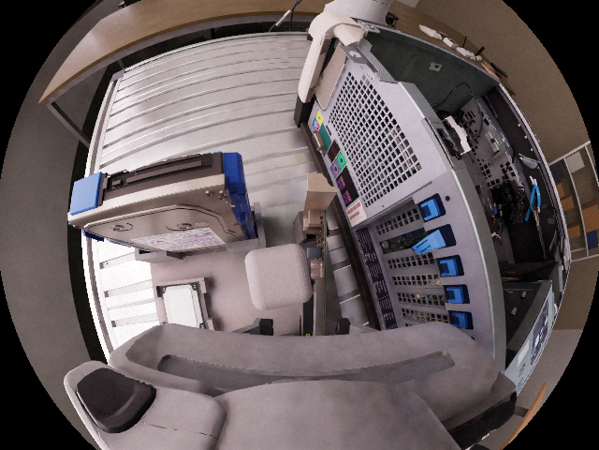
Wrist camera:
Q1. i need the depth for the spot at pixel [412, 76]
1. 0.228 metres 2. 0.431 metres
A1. 1

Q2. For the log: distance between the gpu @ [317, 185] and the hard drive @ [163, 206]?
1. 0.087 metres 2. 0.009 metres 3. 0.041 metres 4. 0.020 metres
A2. 1

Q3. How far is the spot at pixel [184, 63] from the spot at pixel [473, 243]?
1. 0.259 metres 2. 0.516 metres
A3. 2

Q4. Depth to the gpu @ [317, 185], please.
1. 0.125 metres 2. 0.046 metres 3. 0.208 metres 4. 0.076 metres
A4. 1

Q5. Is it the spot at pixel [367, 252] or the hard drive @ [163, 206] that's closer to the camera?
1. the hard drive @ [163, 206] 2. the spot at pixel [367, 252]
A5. 1

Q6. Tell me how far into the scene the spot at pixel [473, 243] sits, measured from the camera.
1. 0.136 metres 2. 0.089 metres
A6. 2

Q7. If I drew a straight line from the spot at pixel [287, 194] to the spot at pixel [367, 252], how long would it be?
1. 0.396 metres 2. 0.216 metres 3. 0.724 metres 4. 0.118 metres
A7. 4

